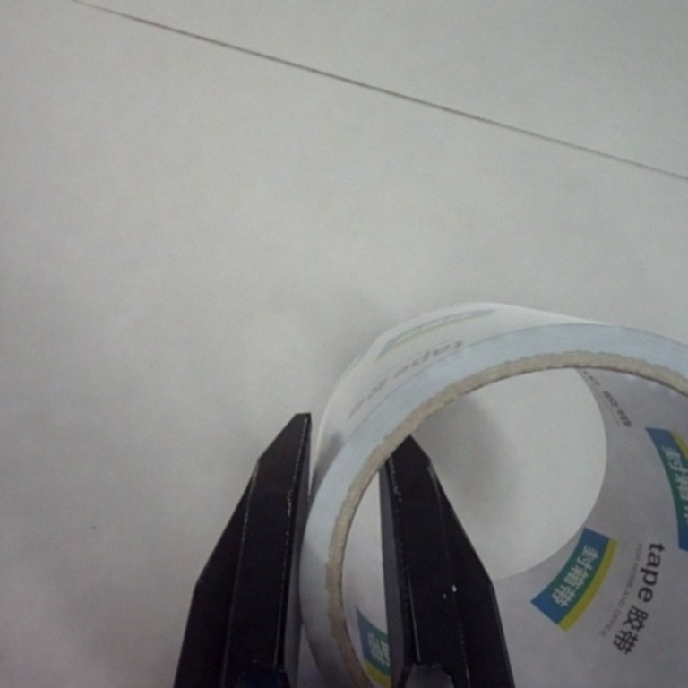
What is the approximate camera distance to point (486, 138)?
22.3 cm

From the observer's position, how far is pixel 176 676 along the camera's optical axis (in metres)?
0.071

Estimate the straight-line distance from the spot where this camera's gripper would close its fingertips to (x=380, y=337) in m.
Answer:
0.027

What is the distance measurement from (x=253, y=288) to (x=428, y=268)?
0.075m

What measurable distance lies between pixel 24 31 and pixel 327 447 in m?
0.256

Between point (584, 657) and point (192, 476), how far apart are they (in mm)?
141

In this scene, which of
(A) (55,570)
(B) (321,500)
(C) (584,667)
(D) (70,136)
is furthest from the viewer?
(D) (70,136)

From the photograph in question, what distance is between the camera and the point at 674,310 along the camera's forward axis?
21.0cm

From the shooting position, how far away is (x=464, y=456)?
19.6 cm

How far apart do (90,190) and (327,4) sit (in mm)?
142

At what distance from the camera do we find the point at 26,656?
6.98 inches

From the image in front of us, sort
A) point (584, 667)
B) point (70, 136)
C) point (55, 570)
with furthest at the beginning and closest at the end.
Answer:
point (70, 136) > point (55, 570) > point (584, 667)

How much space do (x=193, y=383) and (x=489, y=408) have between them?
12.1cm

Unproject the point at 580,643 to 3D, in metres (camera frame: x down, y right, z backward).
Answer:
(0.069, 0.055, -0.113)

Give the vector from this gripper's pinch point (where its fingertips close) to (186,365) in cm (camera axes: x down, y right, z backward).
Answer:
(-0.8, -6.4, -8.5)

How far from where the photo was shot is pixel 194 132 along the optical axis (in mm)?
219

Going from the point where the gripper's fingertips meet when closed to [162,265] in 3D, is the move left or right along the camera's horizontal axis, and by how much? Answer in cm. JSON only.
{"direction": "left", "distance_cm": 7.7}

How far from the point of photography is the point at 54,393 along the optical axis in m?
0.195

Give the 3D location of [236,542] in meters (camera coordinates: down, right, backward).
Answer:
(0.034, -0.019, -0.085)

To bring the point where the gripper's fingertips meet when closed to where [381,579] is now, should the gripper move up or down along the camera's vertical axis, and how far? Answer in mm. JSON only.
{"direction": "down", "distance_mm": 43}

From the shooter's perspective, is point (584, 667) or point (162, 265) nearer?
point (584, 667)

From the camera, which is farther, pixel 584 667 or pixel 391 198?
pixel 391 198

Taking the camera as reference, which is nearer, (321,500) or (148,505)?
(321,500)

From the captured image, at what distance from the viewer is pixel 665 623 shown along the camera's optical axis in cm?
10.3

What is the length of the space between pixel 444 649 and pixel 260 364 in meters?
0.145

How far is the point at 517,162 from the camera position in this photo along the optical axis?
0.726 ft

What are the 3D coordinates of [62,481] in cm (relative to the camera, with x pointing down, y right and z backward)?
(5.3, -10.9, -18.9)
